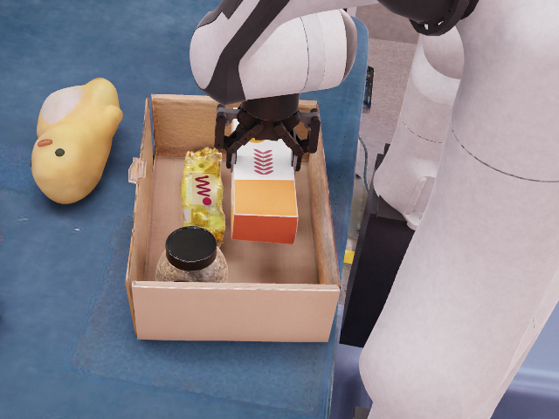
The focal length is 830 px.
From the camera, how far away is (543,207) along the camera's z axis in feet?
1.83

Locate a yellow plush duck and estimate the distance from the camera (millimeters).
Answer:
[79,155], 1168 millimeters

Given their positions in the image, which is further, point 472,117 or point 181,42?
point 181,42

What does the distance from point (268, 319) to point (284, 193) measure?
17.5 cm

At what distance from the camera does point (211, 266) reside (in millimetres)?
1054

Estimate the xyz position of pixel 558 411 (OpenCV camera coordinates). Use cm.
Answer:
(35.6, 25.8, 106.5)

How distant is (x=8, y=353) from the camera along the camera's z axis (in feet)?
3.39

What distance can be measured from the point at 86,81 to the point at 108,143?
236 millimetres

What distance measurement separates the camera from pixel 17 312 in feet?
3.54

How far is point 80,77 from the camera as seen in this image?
143.0 centimetres

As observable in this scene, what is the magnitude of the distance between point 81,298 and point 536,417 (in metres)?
0.61

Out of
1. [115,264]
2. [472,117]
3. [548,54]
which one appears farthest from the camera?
[115,264]

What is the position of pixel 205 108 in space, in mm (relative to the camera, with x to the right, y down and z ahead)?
(-111, -152, 1250)

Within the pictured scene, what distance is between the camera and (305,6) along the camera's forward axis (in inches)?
28.84

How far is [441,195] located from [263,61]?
0.32 metres

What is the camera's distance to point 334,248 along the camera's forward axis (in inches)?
41.59

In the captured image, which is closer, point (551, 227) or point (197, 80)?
point (551, 227)

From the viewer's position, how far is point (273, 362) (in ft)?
3.47
